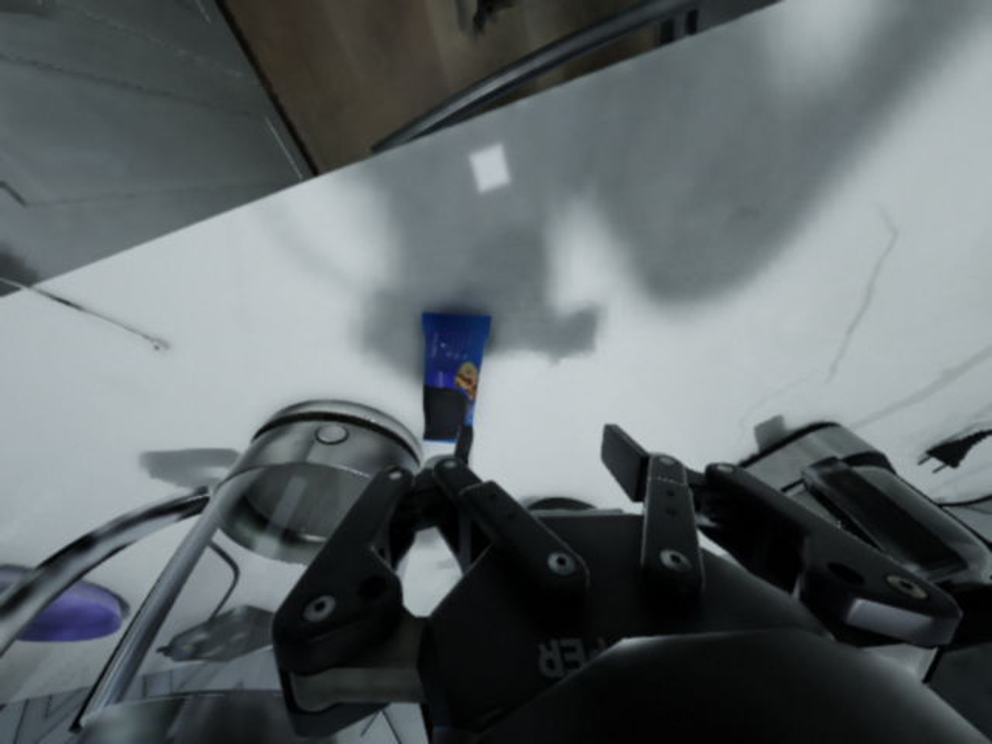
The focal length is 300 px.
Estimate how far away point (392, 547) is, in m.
0.10
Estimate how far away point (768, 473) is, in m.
0.33
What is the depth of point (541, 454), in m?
0.32
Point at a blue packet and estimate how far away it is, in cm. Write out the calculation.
Location: (450, 411)
Edges: (423, 379), (478, 382)
Size in the image = √((478 − 423)² + (382 − 379)²) = 55 px
True size ≈ 4.5 cm
Distance from the camera = focal length × true size / size in the image = 300 × 4.5 / 55 = 24.5 cm
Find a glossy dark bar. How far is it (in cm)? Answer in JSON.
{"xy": [600, 37], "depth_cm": 21.7}
